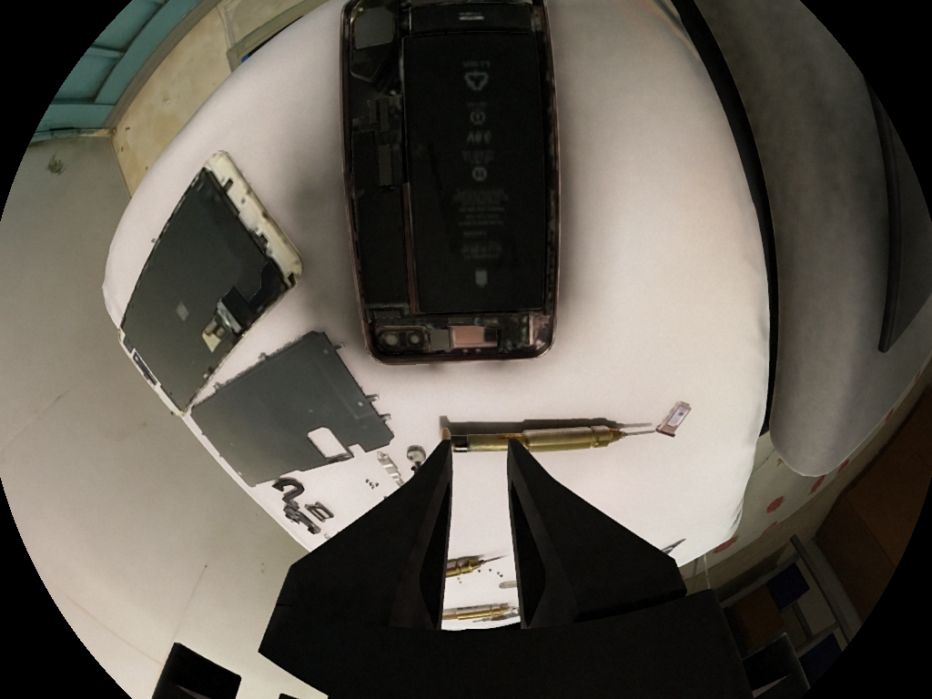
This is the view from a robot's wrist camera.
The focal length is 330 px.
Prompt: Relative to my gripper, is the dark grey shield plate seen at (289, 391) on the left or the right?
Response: left

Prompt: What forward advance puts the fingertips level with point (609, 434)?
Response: 3.2 centimeters

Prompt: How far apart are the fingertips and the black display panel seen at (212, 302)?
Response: 14.1 centimeters

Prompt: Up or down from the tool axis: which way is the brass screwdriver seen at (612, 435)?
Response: down

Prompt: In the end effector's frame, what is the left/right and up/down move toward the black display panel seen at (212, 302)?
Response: left by 12.8 centimeters and up by 4.9 centimeters

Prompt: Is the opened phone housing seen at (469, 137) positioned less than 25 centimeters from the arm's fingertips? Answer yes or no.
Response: yes

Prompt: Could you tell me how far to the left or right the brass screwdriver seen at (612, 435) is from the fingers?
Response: right by 6.8 centimeters

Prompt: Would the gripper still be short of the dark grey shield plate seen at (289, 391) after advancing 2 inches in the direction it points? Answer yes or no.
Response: no

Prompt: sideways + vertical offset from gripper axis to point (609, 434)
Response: right by 6.6 centimeters and down by 2.1 centimeters

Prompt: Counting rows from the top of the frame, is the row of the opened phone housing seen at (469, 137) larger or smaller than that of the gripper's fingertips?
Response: smaller

